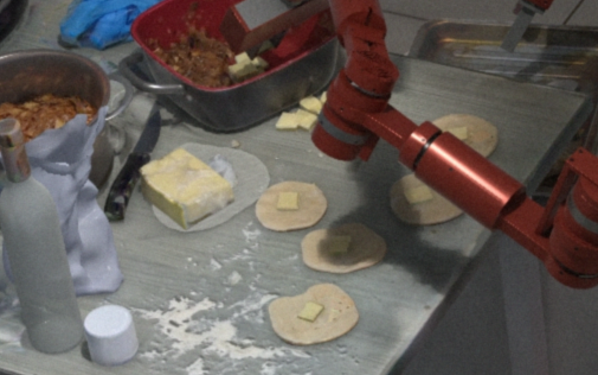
What depth would a depth sensor at the camera report for the yellow cheese block @ (212, 180)?
[A] 173cm
[B] 1304cm
[C] 339cm
[D] 664cm
[C] 339cm
Depth estimate for the frosted glass bottle @ (19, 203), please.
[A] 308cm
[B] 52cm
[C] 170cm
[D] 94cm
[A] 308cm
Quick one: depth of point (400, 345)?
[A] 908cm
[B] 637cm
[C] 314cm
[D] 447cm
[C] 314cm
In terms of distance to the camera, which is greater: point (329, 109) or point (535, 42)?
[A] point (329, 109)
[B] point (535, 42)
[B] point (535, 42)
what is distance of point (348, 186) to the camera
[A] 183cm
[B] 340cm
[C] 631cm
[D] 1172cm
[B] 340cm
Depth estimate for point (190, 374), please.
[A] 495cm
[B] 315cm
[B] 315cm
depth of point (251, 215)
[A] 649cm
[B] 338cm
[B] 338cm
What depth would a depth sensor at the camera report for point (373, 173)?
[A] 624cm
[B] 187cm
[C] 1141cm
[D] 341cm
[D] 341cm
